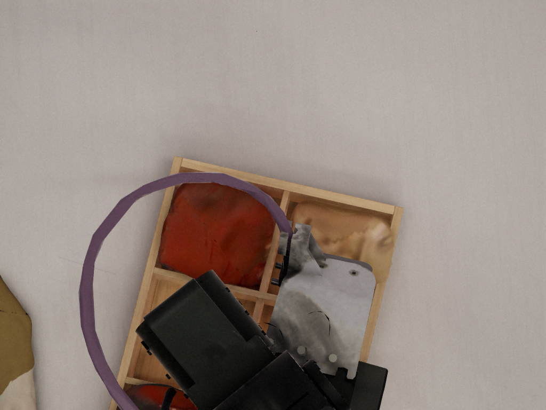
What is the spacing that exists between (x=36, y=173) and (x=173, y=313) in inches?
12.94

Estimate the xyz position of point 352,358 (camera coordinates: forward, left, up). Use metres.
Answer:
(1.092, -0.048, -0.094)

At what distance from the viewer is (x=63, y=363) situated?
4.125 ft

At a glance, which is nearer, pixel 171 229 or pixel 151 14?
pixel 171 229

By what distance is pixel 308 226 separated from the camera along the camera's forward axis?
1.095 m

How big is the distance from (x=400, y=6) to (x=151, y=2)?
17.9cm

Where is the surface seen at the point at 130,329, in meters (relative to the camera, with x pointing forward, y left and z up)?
(1.206, 0.096, -0.084)

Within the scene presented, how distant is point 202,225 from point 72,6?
0.660 feet

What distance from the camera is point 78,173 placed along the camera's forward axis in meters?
1.273

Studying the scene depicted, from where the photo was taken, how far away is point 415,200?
1.261 metres

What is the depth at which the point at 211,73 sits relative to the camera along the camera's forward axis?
1278 mm

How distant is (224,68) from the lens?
4.193 ft

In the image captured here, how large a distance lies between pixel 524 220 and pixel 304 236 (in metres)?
0.233

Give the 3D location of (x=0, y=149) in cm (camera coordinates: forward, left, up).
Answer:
(127.7, 19.4, 3.9)

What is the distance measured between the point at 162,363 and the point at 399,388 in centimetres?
28.5

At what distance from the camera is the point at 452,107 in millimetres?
1268

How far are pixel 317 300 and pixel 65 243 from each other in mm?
254

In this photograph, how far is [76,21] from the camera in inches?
50.63

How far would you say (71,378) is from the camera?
4.120 ft
